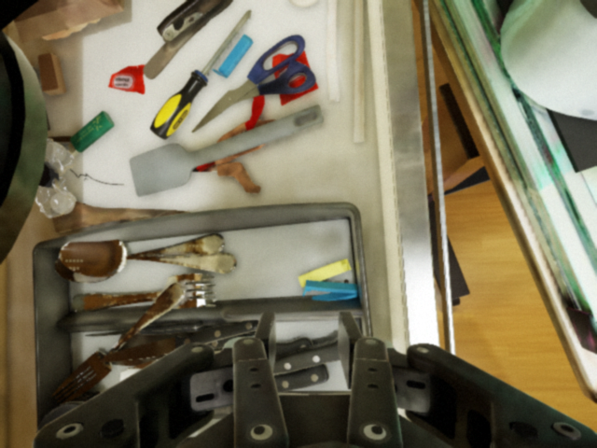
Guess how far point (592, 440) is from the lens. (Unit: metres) 0.078 m.
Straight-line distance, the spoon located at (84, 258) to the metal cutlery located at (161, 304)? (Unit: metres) Close to 0.121 m.
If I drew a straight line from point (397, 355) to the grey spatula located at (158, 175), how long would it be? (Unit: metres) I get 0.385 m.
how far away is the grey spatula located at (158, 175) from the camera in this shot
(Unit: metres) 0.429 m, roughly.
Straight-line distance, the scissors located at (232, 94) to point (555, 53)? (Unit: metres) That's roughly 0.325 m.
